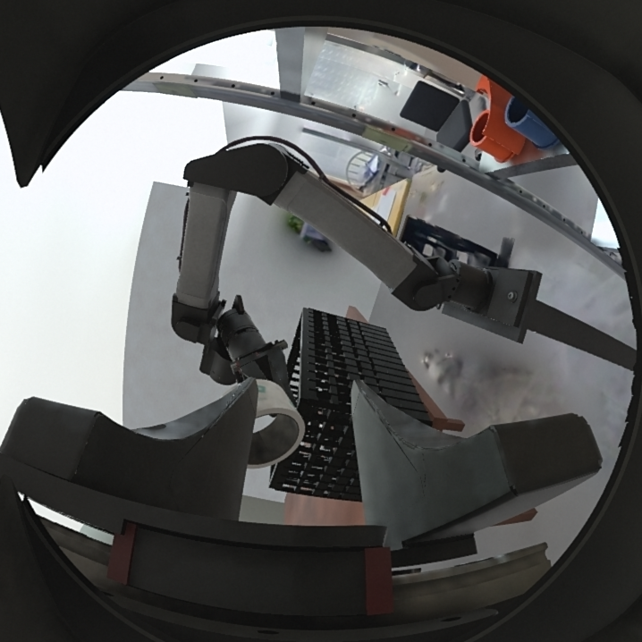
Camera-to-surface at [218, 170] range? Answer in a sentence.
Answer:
The camera is 325 millimeters from the surface at [218, 170].
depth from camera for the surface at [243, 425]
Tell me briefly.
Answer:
Around 121 millimeters.
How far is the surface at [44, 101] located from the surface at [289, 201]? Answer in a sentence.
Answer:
That's roughly 373 millimeters.
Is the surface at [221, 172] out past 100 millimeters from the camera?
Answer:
Yes.
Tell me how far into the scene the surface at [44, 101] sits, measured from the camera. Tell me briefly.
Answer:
About 9 millimeters.
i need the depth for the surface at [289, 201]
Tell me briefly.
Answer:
About 358 millimeters.
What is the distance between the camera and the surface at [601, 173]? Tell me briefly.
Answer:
Approximately 10 millimeters.
